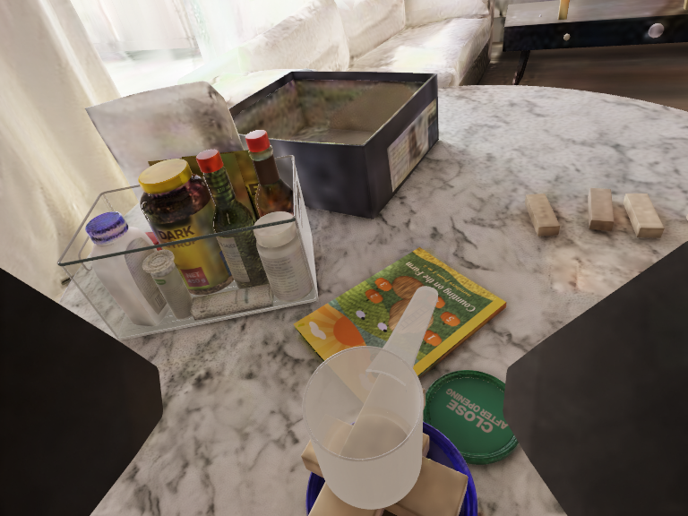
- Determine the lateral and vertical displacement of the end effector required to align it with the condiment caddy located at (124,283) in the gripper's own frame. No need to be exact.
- Go 9 inches left and 4 inches down.
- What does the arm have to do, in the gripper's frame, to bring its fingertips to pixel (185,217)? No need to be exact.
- The gripper should go 7 inches left, 1 inch down and 16 inches forward.
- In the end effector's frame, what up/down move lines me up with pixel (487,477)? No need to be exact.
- You'd move 8 inches down.
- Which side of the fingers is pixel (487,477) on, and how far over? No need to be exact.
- Should be 5 inches right.
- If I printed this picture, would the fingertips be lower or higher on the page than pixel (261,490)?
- The fingertips are higher in the picture.
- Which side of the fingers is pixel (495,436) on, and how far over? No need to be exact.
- Should be 5 inches right.
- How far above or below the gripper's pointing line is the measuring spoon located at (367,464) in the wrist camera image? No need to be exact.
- Go 2 inches down.
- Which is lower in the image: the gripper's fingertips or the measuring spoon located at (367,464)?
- In the image, the measuring spoon located at (367,464) appears lower than the gripper's fingertips.
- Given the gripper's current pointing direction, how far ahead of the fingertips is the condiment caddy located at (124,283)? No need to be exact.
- Roughly 14 inches ahead of the tips.
